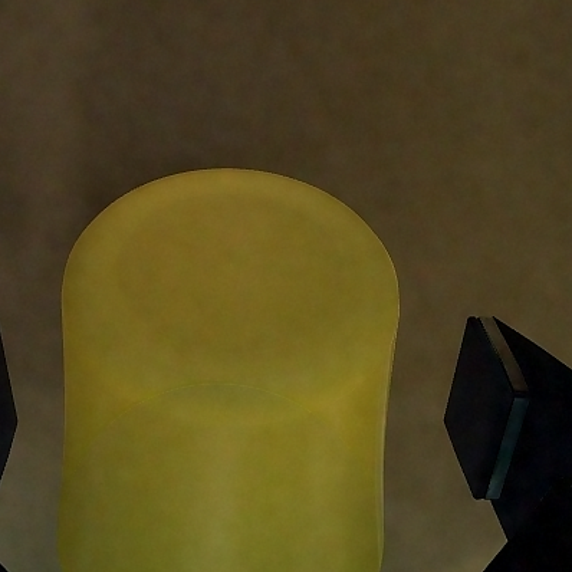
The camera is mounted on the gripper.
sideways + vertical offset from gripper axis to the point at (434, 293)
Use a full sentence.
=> The sideways and vertical offset from the gripper's axis to the point at (434, 293) is 5.5 cm right and 1.5 cm down.
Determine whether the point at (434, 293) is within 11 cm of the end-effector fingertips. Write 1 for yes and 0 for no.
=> 1
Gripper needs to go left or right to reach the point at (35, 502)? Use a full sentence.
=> Compared with the jaws, the point at (35, 502) is off to the left.
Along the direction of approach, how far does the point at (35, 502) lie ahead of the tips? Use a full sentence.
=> Depth-wise, along the approach, the point at (35, 502) lies in front of the fingers by 3.9 cm.
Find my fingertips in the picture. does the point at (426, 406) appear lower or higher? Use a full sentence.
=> The point at (426, 406) is lower in the picture.
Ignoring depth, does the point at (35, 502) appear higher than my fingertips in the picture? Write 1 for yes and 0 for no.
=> 0.
